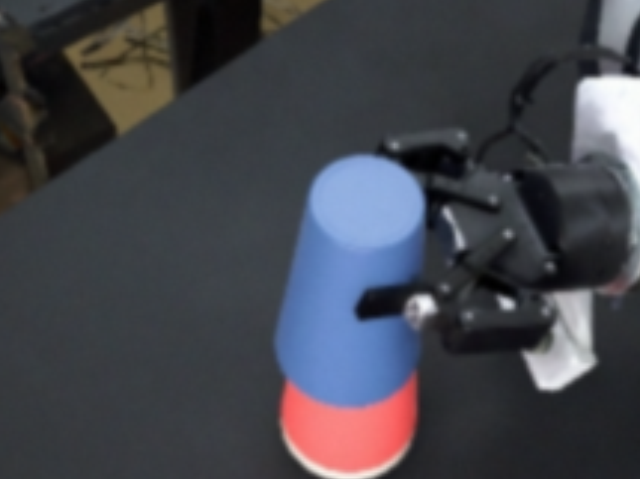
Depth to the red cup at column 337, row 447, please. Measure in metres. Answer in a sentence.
Along the camera's viewing axis, the red cup at column 337, row 447 is 0.775 metres out.

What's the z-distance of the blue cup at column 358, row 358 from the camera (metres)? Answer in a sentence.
From the lens, the blue cup at column 358, row 358 is about 0.696 metres away.

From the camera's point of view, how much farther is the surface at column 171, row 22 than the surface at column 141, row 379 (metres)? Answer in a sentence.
Compared with the surface at column 141, row 379, the surface at column 171, row 22 is farther from the lens by 0.403 metres.

